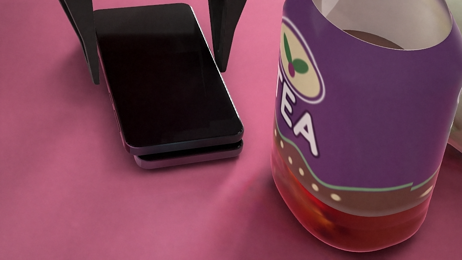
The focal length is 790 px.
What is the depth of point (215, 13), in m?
0.59
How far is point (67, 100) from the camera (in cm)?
55.6
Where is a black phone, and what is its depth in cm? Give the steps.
Location: (182, 84)
Opposite edges: (108, 91), (216, 62)
Size in pixels = √((216 − 108)² + (91 − 62)²) = 112 px
Actual size ≈ 8.3 cm
Distance = focal length × actual size ÷ size in pixels = 790 × 8.3 ÷ 112 = 58.5 cm
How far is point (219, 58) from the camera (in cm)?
57.6
